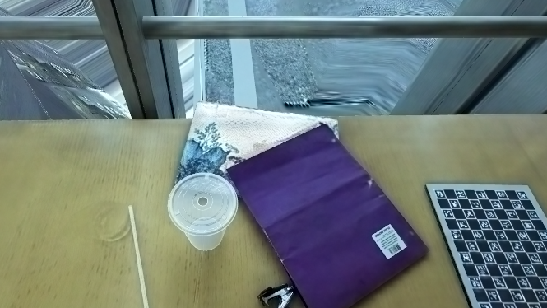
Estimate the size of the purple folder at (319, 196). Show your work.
Physical size ~ 29.2 cm
Edge pixels: (287, 140), (373, 289)
Size in pixels = sqrt((373 - 287)**2 + (289 - 140)**2) = 172 px
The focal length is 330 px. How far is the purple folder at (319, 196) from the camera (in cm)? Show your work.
Depth = focal length * physical size / size in pixels = 330 * 29.2 / 172 = 56.0 cm
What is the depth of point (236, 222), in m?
0.573
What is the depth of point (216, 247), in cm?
54.7
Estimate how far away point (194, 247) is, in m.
0.546
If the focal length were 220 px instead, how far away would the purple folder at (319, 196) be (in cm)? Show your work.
Depth = focal length * physical size / size in pixels = 220 * 29.2 / 172 = 37.3 cm
